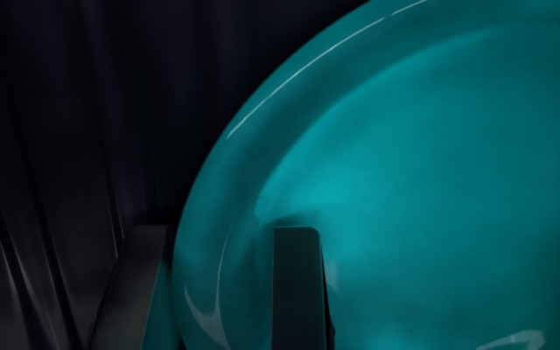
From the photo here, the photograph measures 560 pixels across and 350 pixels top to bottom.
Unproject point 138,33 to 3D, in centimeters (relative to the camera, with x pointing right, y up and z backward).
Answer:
(-2.0, 2.0, -8.7)

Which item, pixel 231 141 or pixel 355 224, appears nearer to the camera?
pixel 231 141

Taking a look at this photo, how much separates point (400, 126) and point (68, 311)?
67 millimetres

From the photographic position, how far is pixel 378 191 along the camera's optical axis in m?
0.105

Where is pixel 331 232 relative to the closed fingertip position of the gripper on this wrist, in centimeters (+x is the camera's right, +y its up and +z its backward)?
(1.8, 0.6, -0.5)

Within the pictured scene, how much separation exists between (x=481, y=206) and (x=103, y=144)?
68 mm

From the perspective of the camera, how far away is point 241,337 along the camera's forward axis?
0.103 metres

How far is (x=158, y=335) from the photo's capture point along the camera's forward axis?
0.085 metres

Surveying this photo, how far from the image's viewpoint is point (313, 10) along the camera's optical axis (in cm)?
9.1

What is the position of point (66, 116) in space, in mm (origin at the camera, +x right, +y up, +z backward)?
(-31, 9, -91)

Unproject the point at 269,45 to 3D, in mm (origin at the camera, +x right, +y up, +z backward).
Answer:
(-2, 19, -92)

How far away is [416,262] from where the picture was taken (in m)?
0.118

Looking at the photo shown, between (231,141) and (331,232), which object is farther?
(331,232)

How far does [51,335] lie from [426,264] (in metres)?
0.071

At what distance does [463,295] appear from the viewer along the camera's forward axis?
12.7 centimetres

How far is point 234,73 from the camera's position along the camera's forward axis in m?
0.092

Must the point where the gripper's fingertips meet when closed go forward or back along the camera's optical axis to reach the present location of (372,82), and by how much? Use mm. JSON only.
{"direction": "back", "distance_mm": 17}

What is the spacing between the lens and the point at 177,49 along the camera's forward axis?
0.294 ft

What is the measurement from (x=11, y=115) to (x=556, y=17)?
0.077 metres

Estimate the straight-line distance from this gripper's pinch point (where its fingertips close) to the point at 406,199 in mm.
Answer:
33

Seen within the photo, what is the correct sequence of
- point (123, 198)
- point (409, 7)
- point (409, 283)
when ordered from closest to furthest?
point (409, 7)
point (123, 198)
point (409, 283)

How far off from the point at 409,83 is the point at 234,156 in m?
0.030

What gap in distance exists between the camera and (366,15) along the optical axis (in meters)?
0.078

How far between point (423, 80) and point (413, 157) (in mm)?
15

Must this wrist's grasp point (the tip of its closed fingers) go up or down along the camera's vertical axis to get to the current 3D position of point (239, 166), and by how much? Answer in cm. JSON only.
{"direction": "up", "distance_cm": 1.7}

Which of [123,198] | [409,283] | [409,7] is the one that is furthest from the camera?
[409,283]

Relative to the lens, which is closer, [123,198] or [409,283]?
[123,198]
